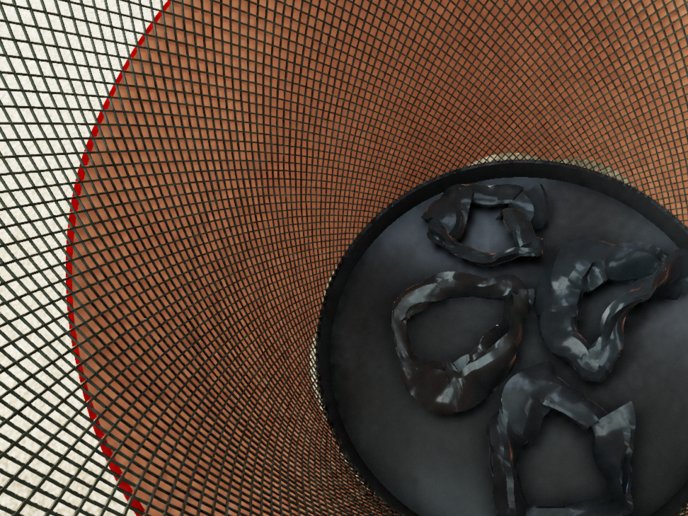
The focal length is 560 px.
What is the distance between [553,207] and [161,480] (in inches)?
8.67

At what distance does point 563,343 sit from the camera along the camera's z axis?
0.753 feet

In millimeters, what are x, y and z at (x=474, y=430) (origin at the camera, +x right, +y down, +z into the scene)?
(56, 74, 233)

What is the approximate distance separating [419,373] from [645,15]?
160 millimetres

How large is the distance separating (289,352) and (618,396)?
0.138 m

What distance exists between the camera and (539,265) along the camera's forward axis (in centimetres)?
25.7

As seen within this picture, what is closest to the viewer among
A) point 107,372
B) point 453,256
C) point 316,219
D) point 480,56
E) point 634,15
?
point 107,372

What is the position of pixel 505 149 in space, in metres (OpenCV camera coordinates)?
(0.078, -0.052, 0.269)

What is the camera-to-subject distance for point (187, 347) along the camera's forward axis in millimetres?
156

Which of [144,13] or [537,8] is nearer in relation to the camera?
[537,8]

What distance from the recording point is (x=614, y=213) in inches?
10.17

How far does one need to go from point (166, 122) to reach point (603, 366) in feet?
0.603

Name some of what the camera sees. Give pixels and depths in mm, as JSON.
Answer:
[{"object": "trash bin", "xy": [195, 315], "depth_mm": 167}]

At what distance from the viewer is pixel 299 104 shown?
0.676ft

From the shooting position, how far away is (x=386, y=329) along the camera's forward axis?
0.862ft

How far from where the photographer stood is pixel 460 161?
0.275 m

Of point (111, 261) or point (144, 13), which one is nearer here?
point (111, 261)

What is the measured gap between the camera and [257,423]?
17.1 cm
